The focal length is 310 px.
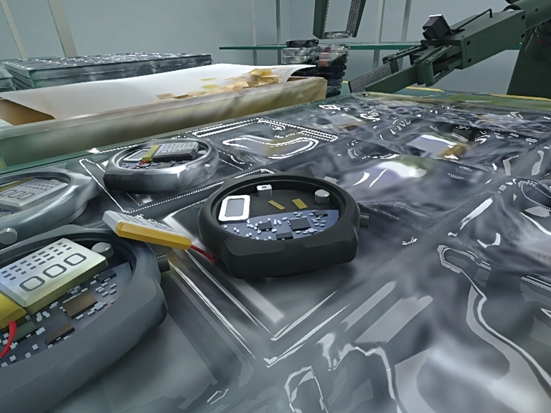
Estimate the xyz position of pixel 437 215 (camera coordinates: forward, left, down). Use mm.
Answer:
(100, -52, 3)

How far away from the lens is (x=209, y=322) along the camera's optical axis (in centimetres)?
6.1

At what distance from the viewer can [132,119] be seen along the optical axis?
0.617 feet

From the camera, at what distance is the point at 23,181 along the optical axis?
0.363 ft

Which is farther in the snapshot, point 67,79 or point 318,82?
point 67,79

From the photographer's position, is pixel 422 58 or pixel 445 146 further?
pixel 422 58

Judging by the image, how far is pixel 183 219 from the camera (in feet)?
0.330

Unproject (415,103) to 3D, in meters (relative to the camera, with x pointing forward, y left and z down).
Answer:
(0.239, -0.107, -0.079)

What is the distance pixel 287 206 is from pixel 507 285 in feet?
0.187

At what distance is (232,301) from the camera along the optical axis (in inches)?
2.70

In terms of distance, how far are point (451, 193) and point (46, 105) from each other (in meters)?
0.303

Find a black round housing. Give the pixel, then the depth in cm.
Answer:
(251, 242), 7.1 cm

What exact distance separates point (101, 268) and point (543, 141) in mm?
187

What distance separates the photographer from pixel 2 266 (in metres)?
0.071

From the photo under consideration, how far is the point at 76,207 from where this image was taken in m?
0.101

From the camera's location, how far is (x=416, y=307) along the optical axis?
0.214 feet

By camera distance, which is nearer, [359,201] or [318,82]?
[359,201]

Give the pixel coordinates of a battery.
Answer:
(172, 240)
